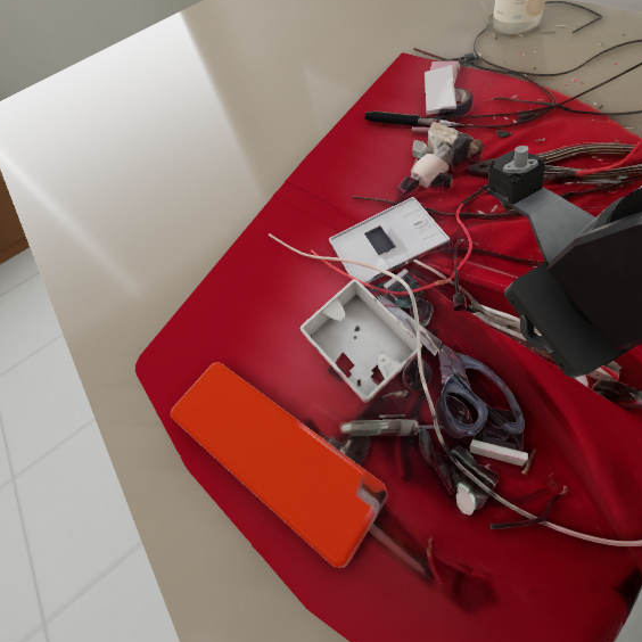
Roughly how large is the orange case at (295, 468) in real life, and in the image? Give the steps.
True span ≈ 22.6 cm
Opposite edges: (197, 380), (366, 532)
Apparent span = sqrt((366 - 197)^2 + (532 - 380)^2) = 227 px
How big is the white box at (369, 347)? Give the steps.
True span ≈ 9.8 cm
Opposite edges: (328, 301), (394, 375)
Apparent span = sqrt((394 - 328)^2 + (375 - 301)^2) = 99 px
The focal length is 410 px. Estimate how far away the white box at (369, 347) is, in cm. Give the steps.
Depth = focal length * true span / apparent span = 410 * 9.8 / 99 = 40.6 cm
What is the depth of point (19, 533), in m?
1.195
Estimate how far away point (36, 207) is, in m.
0.749
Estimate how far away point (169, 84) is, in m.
0.939
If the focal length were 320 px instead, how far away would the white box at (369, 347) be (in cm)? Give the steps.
Depth = focal length * true span / apparent span = 320 * 9.8 / 99 = 31.7 cm
